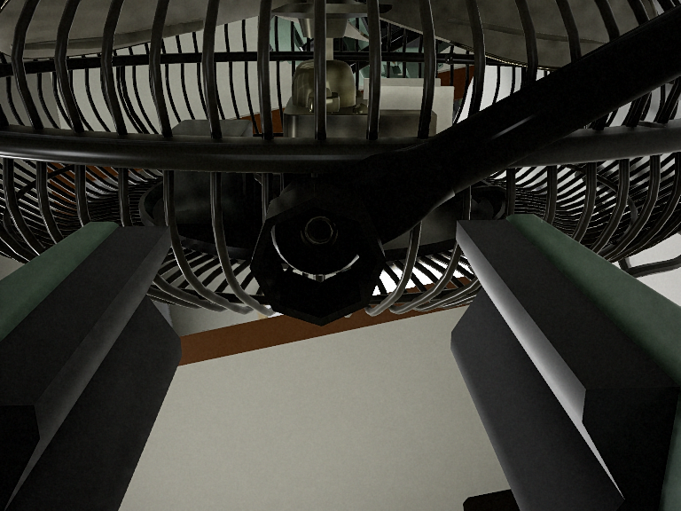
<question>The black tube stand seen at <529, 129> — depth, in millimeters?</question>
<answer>112</answer>
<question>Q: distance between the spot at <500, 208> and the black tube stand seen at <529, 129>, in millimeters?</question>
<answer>149</answer>
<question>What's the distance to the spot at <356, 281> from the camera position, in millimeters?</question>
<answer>117</answer>
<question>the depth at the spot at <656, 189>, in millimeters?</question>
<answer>147</answer>
